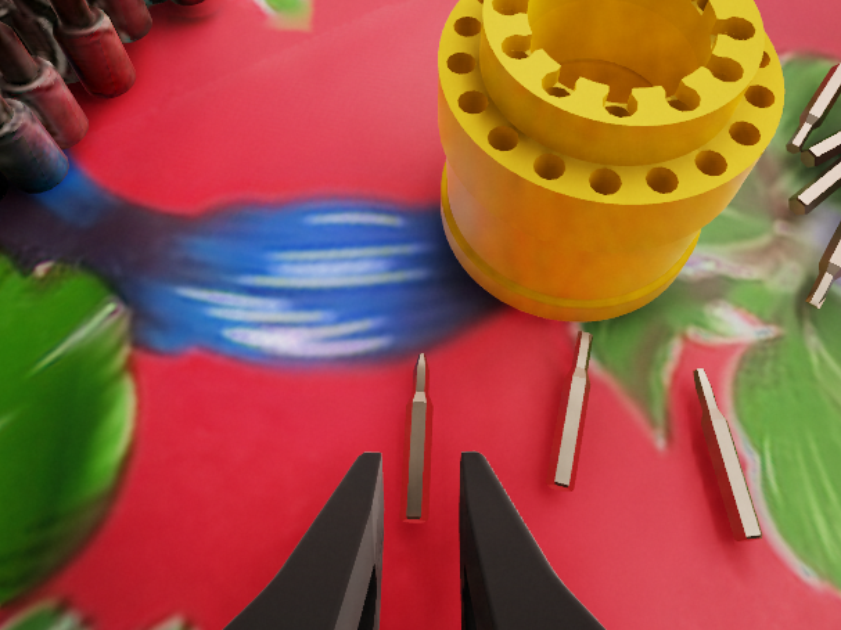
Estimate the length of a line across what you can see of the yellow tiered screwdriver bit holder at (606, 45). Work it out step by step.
True size ≈ 5.0 cm
Edges: (449, 17), (721, 210)
Size in the image = √((721 − 449)² + (210 − 17)²) = 334 px
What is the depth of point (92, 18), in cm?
14.3
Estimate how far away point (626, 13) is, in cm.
11.3
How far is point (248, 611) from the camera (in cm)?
6.4
